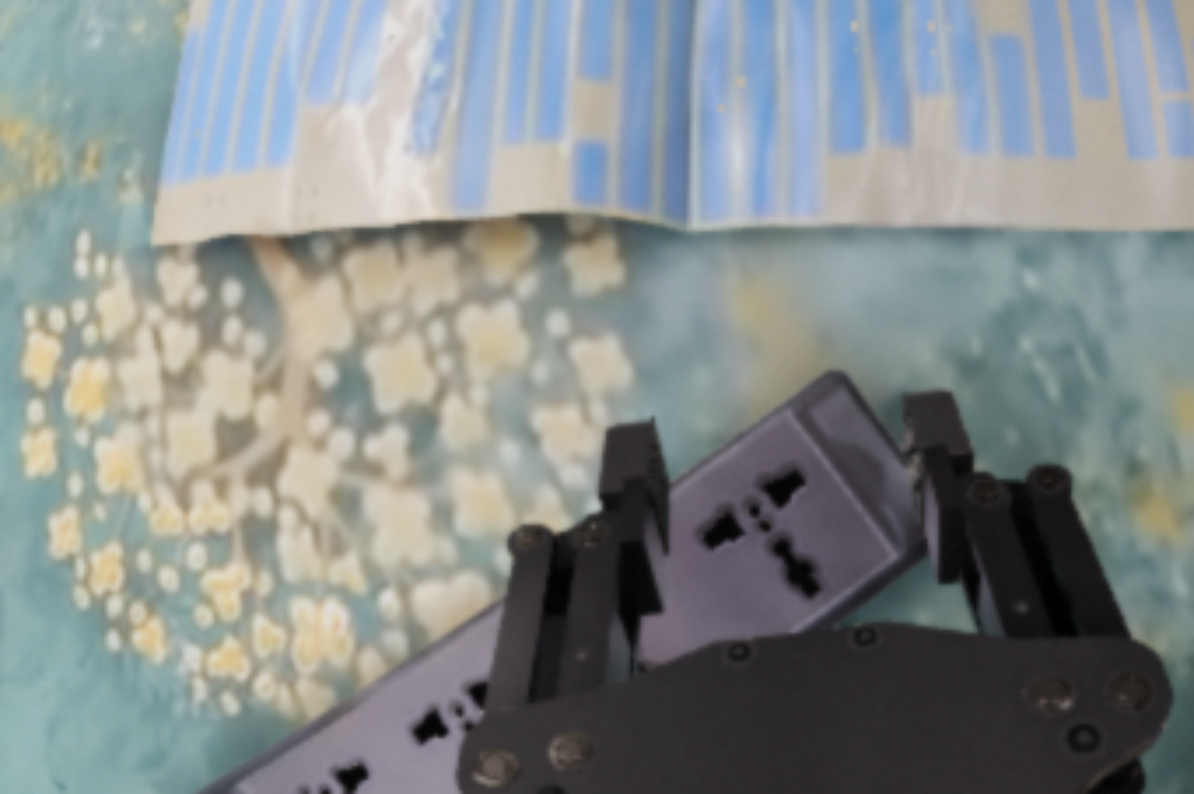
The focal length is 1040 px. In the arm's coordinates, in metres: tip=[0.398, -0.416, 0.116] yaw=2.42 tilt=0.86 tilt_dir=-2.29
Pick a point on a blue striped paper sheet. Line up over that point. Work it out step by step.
Blue striped paper sheet: pixel (835, 89)
Going straight down, the gripper lands at: (789, 475)
Gap right in the picture ≈ 0.028 m
Gap up in the picture ≈ 0.114 m
Picture right, in the arm's axes = (cos(yaw), sin(yaw)) = (cos(2.42), sin(2.42)) = (-0.751, 0.661)
Picture up, in the arm's axes = (-sin(yaw), cos(yaw)) = (-0.661, -0.751)
Move = gap right * picture right + gap up * picture up = 0.028 * (-0.751, 0.661) + 0.114 * (-0.661, -0.751) = (-0.096, -0.067) m
Target = tip + move = (0.398, -0.416) + (-0.096, -0.067) = (0.302, -0.483) m
Distance to move = sqrt((-0.096)^2 + (-0.067)^2) = 0.117 m
Lined up already (within 0.02 m)? 0.117 >= 0.02, so no
